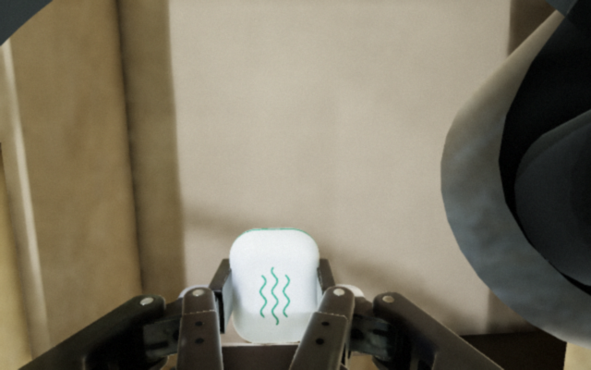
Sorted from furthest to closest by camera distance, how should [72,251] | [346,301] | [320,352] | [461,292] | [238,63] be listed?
1. [461,292]
2. [238,63]
3. [72,251]
4. [346,301]
5. [320,352]

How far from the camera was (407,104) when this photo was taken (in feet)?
0.73

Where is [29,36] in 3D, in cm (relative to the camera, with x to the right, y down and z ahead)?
(-10.2, -5.7, 12.9)

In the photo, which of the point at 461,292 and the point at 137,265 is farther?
the point at 461,292

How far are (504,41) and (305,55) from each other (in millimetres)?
132

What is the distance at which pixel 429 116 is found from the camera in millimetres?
226

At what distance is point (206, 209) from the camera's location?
226 mm

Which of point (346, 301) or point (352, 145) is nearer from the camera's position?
point (346, 301)

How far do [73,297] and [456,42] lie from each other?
0.26 metres

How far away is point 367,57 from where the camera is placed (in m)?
0.22

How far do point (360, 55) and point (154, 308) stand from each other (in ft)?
0.60

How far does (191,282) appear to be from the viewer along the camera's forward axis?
0.762 feet

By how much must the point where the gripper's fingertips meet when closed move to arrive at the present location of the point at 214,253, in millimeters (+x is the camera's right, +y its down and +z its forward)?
(-45, -1, 47)

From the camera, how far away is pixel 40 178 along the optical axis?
133mm

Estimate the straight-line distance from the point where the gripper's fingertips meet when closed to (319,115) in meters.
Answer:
0.10

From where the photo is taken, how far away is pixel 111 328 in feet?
0.36

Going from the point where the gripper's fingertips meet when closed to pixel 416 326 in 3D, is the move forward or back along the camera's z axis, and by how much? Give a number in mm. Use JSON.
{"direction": "back", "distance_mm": 72}

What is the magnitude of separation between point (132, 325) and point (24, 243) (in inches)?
2.22

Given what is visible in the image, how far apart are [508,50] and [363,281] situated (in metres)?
0.18

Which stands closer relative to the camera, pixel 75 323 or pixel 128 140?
pixel 75 323

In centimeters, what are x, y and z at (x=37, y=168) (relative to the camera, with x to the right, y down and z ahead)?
(-10.1, -0.6, 13.2)

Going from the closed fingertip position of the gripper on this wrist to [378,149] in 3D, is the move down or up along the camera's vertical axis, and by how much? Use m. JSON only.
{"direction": "up", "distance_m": 0.072}

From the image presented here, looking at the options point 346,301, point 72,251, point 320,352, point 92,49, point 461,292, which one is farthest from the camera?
point 461,292

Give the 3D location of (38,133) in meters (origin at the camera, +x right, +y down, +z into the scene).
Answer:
(-0.101, -0.020, 0.133)

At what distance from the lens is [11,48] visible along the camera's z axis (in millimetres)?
121

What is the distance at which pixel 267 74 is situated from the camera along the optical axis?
215 millimetres

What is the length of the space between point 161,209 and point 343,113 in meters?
0.14
